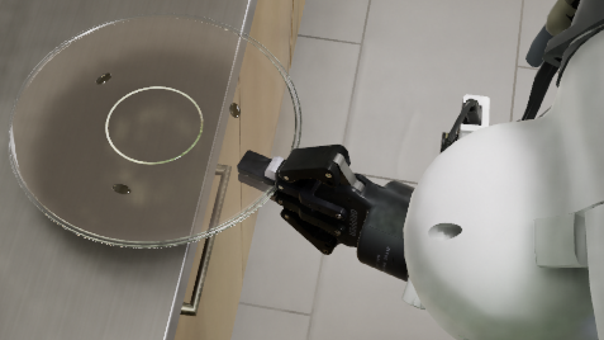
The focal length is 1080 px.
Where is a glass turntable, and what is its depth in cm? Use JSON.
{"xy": [84, 118], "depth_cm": 97.6}
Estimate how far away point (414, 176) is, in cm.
199.7
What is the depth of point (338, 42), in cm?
214.6
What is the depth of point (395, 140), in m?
2.035
